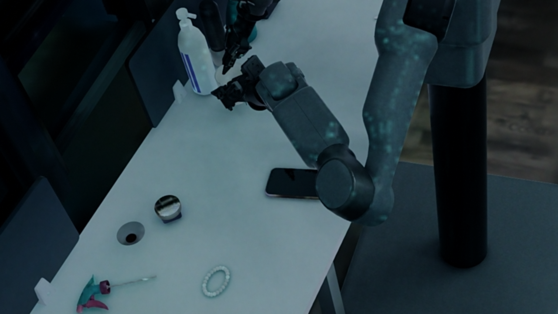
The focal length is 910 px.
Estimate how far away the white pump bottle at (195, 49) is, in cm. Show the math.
Actual span ~ 7.1 cm
Opposite edges: (181, 55), (207, 46)
Span in the image = sqrt((207 - 181)**2 + (55 - 46)**2) = 28 px
Depth = focal length * actual span / span in the image = 910 * 7.1 / 28 = 230.8 cm
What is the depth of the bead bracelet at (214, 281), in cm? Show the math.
Actual span ~ 7.6 cm
Opposite edges: (204, 293), (226, 268)
Span in the image = sqrt((226 - 204)**2 + (293 - 268)**2) = 33 px
Depth = focal length * actual span / span in the image = 910 * 7.6 / 33 = 209.6 cm
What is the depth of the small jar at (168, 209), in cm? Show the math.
Actual span ~ 6.3 cm
Opposite edges: (163, 196), (173, 221)
Span in the image = sqrt((173 - 163)**2 + (221 - 196)**2) = 27 px
Depth = focal length * actual span / span in the image = 910 * 6.3 / 27 = 212.3 cm
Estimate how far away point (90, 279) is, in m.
2.045
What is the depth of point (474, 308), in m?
2.406
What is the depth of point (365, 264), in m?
2.553
